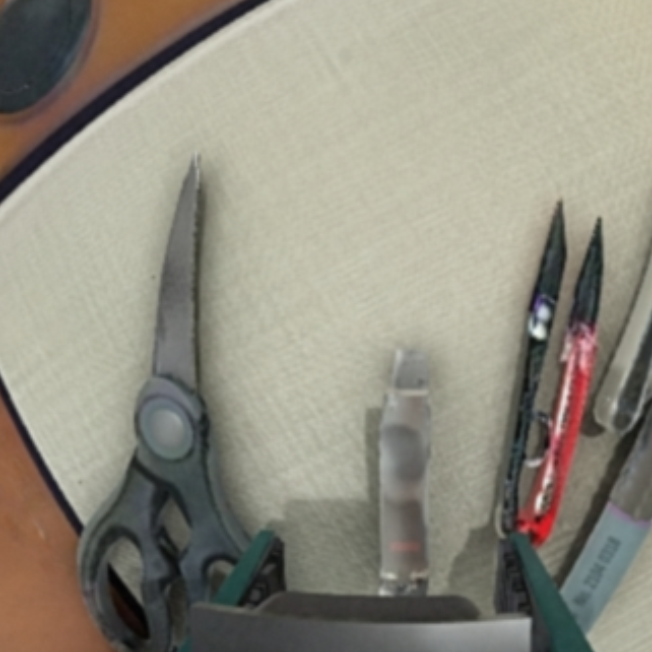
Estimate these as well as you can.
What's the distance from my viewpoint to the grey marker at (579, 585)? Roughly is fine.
Roughly 0.13 m from the viewpoint.
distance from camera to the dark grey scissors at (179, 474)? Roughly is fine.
Its depth is about 0.15 m.
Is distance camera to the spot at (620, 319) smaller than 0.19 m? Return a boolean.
True
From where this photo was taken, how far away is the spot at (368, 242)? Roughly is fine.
That's 0.14 m.
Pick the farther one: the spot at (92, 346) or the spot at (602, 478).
My answer is the spot at (92, 346).
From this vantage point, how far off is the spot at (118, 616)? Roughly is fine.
Approximately 0.17 m.
